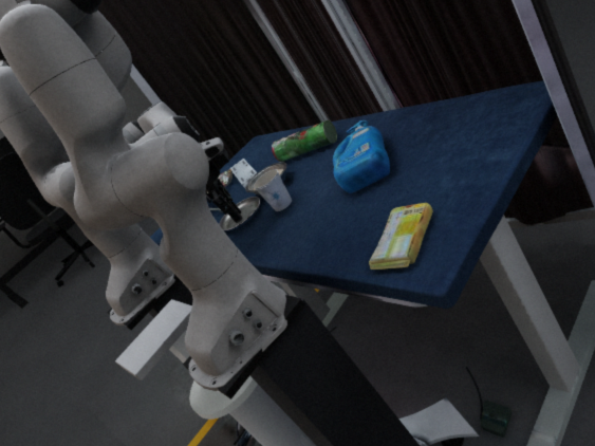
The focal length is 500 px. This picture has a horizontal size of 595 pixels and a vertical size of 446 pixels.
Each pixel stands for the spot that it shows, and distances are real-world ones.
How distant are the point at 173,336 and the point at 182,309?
72 millimetres

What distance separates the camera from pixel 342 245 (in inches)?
39.16

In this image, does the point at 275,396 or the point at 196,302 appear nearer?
the point at 196,302

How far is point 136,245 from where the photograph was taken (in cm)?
126.6

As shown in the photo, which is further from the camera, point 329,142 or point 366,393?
point 329,142

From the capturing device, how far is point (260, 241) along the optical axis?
1212 millimetres

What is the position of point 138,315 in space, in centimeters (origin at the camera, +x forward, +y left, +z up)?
(125.0, 38.9, -22.6)

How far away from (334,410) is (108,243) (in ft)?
2.181

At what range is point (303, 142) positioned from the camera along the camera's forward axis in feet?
4.702

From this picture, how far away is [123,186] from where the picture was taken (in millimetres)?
754

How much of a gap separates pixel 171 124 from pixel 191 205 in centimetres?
36.0

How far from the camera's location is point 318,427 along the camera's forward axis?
97.3 cm

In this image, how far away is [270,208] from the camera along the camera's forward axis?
1.327 meters

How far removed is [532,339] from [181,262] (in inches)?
33.09

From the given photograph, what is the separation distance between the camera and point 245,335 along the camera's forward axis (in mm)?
877

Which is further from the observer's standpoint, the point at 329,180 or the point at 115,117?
the point at 329,180

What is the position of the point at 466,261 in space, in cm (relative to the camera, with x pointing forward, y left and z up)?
(78.3, -26.3, -6.0)
